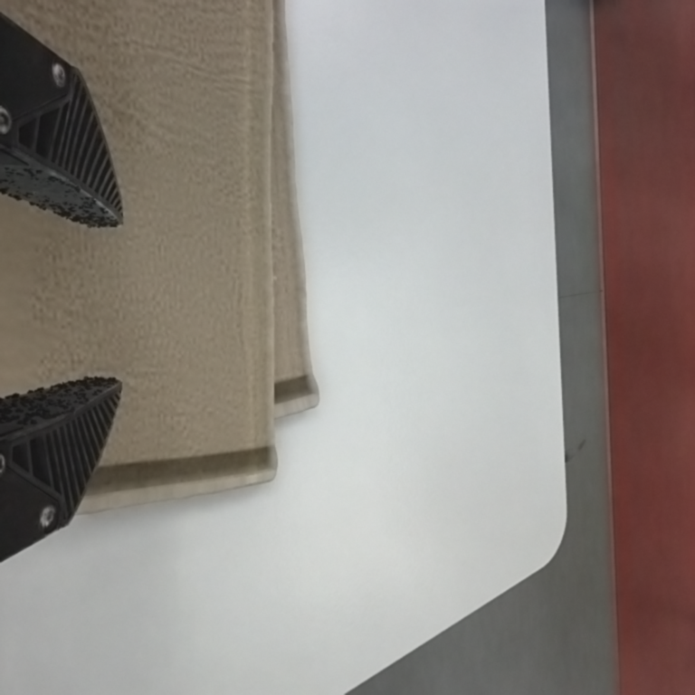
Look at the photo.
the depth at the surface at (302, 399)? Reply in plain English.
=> The surface at (302, 399) sits about 33 cm away.
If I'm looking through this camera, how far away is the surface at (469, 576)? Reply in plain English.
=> Estimated at 44 cm.
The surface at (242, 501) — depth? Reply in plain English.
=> It's about 32 cm away.
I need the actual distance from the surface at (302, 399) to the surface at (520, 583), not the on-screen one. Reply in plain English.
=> About 174 cm, straight-line.
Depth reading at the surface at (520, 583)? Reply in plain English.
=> Estimated at 184 cm.
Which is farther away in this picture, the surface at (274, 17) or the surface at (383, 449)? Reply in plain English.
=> The surface at (383, 449) is further.
